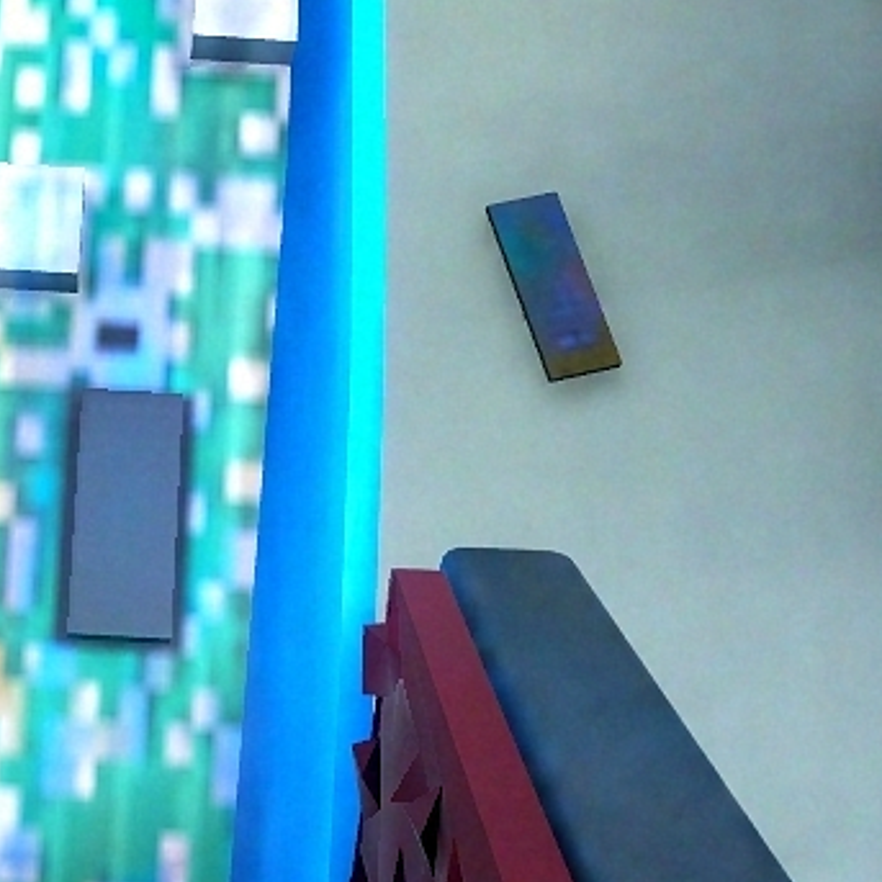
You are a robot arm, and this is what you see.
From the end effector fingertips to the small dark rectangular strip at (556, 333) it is 0.21 meters.
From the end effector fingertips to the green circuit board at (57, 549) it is 0.01 meters.
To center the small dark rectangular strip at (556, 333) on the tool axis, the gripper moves 0.06 meters right and 0.03 meters down.
